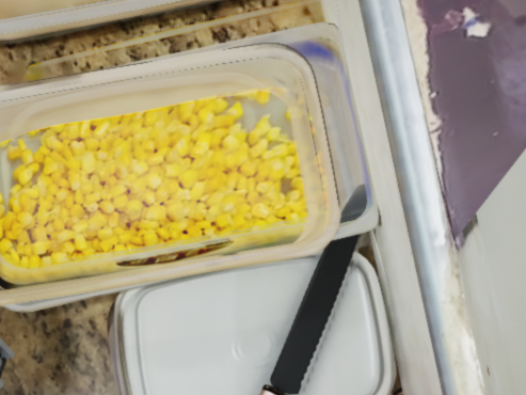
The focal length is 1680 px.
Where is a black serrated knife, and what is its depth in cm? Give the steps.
Position in the image: (298, 343)
Endpoints: (288, 333), (319, 347)
Apparent size = sqrt((319 - 288)**2 + (347 - 333)**2) = 34 px
Actual size ~ 2.6 cm
Depth = focal length * actual size / apparent size = 1680 * 2.6 / 34 = 128.5 cm
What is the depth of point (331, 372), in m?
1.28
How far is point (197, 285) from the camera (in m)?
1.29
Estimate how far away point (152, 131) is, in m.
1.23
